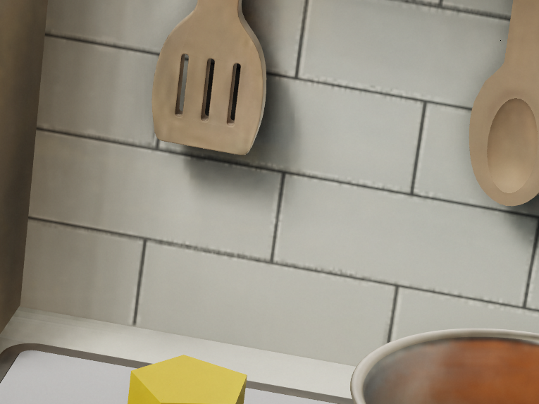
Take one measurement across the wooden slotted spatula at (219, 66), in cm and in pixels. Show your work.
True size ≈ 4.0 cm
Edge pixels: (158, 56), (266, 74)
Apparent size = √((266 - 158)² + (74 - 56)²) = 109 px
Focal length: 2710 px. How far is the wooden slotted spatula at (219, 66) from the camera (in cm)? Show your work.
Depth = focal length × true size / apparent size = 2710 × 4.0 / 109 = 99.4 cm
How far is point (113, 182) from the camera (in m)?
1.038
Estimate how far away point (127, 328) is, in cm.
105.8
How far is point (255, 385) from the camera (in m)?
1.020
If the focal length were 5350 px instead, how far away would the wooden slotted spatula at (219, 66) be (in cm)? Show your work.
Depth = focal length × true size / apparent size = 5350 × 4.0 / 109 = 196.3 cm
